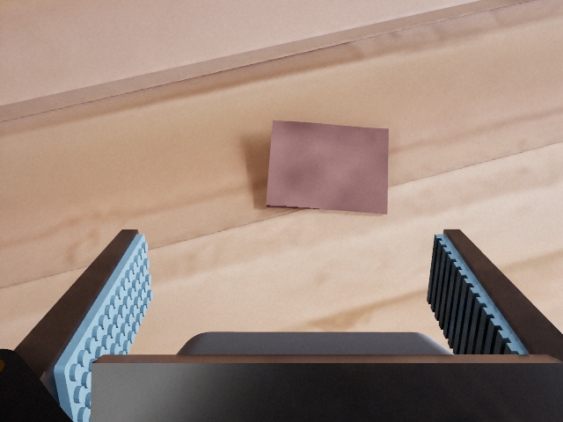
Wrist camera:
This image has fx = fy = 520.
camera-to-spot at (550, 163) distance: 289 mm
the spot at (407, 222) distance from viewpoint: 274 mm
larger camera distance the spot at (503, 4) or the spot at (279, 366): the spot at (503, 4)
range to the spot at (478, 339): 116 mm
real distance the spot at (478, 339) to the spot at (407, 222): 162 mm
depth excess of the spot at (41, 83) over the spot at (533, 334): 217 mm
